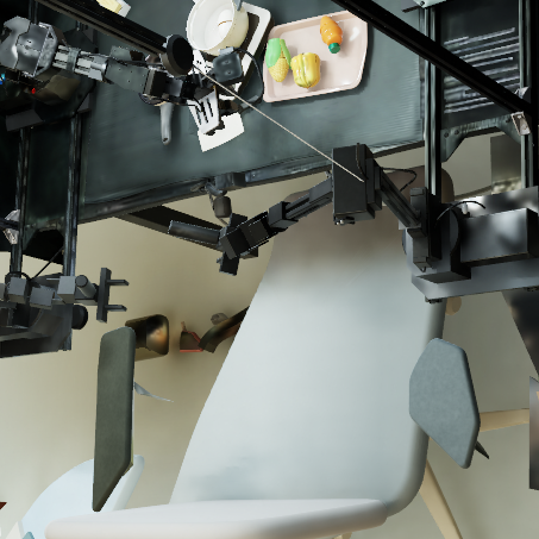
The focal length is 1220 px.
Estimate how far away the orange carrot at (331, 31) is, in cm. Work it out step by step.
Physical span ≈ 6.3 cm
Edges: (331, 19), (331, 53)
Apparent span = 53 − 19 = 34 px
Depth = focal length × physical span / apparent span = 1220 × 6.3 / 34 = 226.1 cm
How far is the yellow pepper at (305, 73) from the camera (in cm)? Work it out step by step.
Physical span ≈ 6.0 cm
Edges: (305, 53), (305, 87)
Apparent span = 87 − 53 = 34 px
Depth = focal length × physical span / apparent span = 1220 × 6.0 / 34 = 215.3 cm
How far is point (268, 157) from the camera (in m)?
2.25
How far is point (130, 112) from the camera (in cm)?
252.4
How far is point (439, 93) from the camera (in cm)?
202.0
